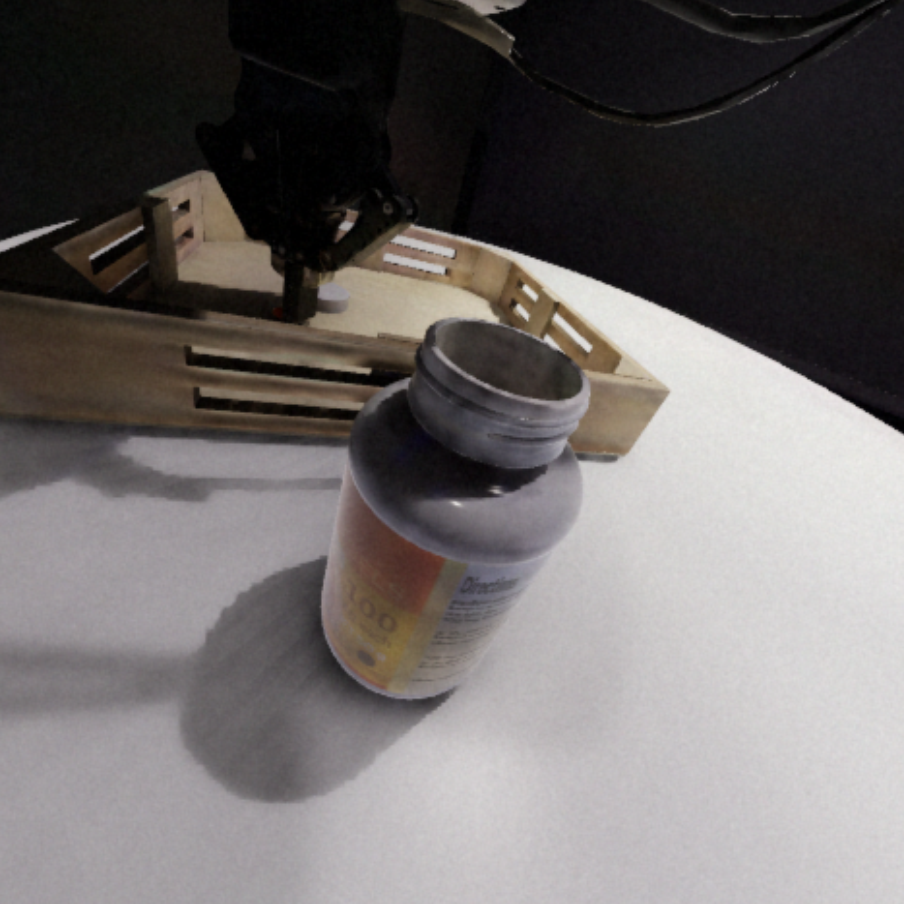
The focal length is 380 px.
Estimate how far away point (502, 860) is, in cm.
8.7
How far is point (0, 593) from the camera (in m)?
0.10
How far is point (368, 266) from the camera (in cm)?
39.6
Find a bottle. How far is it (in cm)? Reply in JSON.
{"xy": [457, 537], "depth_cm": 6.7}
